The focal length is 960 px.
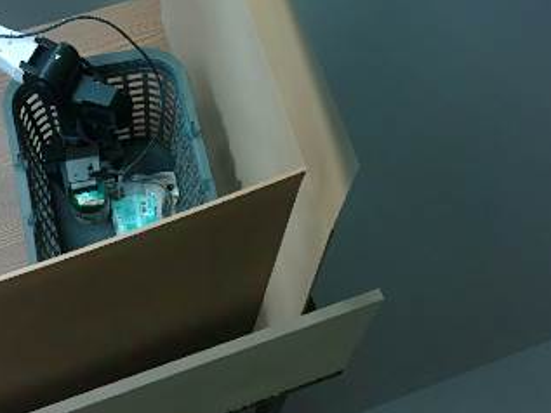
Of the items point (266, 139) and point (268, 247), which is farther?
point (266, 139)

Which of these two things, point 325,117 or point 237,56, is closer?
point 325,117

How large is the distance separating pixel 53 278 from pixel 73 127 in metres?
0.601

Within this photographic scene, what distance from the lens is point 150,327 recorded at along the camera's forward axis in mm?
1232

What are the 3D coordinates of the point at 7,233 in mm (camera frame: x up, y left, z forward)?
(-49, 489, 1739)

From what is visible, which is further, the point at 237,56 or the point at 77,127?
the point at 77,127

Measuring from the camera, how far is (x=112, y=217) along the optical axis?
1.739 meters

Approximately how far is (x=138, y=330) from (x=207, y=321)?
0.121 metres

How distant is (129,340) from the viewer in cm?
124.6

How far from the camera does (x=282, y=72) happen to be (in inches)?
42.97

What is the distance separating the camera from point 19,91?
155.4cm

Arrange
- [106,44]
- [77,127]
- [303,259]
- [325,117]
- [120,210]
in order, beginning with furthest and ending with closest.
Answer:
[106,44] > [120,210] > [77,127] > [303,259] > [325,117]

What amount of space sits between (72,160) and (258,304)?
418 mm

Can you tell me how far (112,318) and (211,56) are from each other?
600 millimetres

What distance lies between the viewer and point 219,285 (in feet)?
3.959

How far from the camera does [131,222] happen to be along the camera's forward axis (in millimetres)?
1681

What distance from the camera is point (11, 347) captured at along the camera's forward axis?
1104 millimetres

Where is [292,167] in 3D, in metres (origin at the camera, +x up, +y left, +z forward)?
(0.047, -0.021, 1.156)

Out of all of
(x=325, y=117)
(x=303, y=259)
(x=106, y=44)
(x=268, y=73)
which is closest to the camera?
(x=325, y=117)

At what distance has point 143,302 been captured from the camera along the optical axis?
3.761 feet

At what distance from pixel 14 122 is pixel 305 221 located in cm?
60.4

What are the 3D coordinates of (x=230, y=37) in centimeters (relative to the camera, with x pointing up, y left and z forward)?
(24.5, 6.5, 138.3)

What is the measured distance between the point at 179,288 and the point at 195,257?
0.266ft
